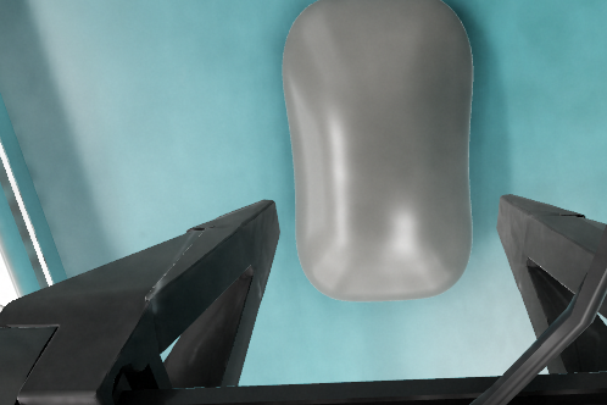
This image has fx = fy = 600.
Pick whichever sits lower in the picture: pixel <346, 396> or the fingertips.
In the picture, pixel <346, 396> appears lower than the fingertips.
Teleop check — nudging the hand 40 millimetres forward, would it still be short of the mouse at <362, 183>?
no
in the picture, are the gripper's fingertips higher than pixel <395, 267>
Yes.
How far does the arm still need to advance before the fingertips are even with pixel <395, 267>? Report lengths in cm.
Roughly 1.8 centimetres ahead of the tips.
